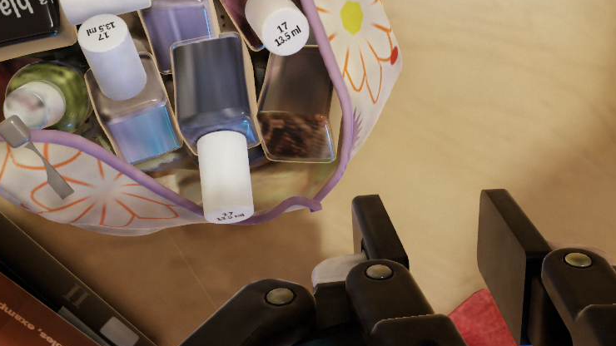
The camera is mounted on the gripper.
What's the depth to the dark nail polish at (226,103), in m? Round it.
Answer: 0.24 meters
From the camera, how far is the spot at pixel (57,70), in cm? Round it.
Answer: 26 centimeters
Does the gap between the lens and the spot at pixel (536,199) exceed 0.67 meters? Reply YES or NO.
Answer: NO
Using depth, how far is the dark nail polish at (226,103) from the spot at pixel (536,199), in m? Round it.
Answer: 0.17 meters
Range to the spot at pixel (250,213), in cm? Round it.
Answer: 24 centimeters
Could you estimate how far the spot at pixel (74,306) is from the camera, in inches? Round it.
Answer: 13 inches
